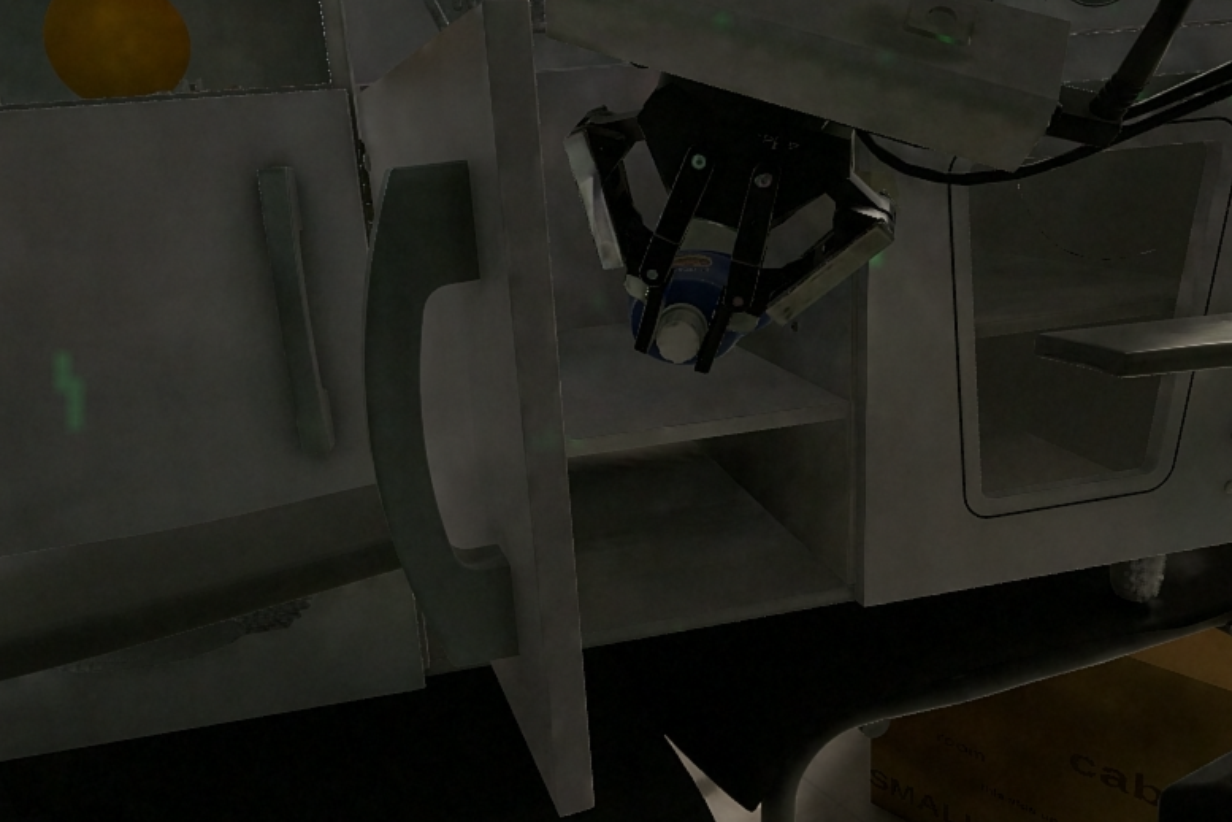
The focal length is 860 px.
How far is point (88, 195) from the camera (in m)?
0.36
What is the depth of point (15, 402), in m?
0.38
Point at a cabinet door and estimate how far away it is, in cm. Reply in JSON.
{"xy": [460, 297], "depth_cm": 22.2}
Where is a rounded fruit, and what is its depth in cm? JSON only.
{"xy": [92, 34], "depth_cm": 39.5}
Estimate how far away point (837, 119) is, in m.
0.23
